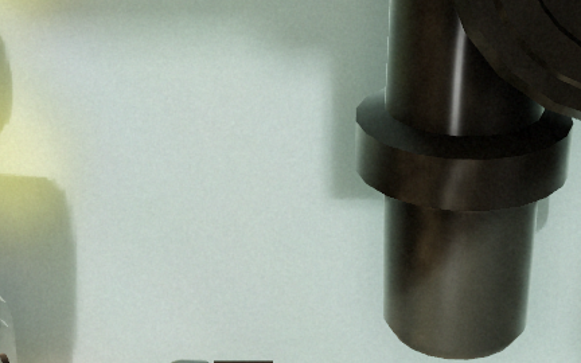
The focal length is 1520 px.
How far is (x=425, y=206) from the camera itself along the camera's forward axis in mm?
128

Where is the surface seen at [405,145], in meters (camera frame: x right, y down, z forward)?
(0.010, -0.003, 0.127)

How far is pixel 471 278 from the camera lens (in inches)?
5.23

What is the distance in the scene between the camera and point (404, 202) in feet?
0.435

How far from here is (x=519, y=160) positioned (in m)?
0.126

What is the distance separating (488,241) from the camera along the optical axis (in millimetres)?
132

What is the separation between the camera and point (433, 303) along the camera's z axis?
135 mm

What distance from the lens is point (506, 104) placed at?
4.98 inches

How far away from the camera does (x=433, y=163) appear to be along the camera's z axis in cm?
12.6

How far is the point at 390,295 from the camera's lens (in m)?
0.138
